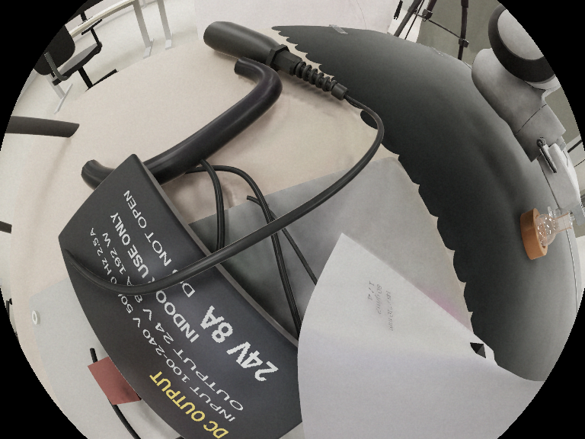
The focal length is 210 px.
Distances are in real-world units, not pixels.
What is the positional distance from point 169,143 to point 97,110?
0.18 m

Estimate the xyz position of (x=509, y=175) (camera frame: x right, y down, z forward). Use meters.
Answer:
(0.395, -0.080, 0.220)

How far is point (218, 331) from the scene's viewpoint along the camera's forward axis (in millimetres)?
74

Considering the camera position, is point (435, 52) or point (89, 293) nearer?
point (89, 293)

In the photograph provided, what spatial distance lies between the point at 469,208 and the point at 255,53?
29.5cm

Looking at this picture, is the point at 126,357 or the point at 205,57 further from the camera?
the point at 205,57

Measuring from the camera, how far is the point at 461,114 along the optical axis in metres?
0.24

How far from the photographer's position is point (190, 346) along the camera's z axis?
69 mm

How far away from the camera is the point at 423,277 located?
0.13m

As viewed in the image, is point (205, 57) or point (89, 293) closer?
point (89, 293)

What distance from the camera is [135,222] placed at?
84mm

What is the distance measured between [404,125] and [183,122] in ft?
0.78

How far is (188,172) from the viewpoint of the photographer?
0.14 meters

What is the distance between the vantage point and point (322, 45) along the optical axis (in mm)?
247

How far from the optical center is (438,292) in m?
0.12

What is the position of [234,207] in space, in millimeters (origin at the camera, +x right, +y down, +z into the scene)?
(-37, -7, 128)

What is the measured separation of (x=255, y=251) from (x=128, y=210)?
0.254 ft
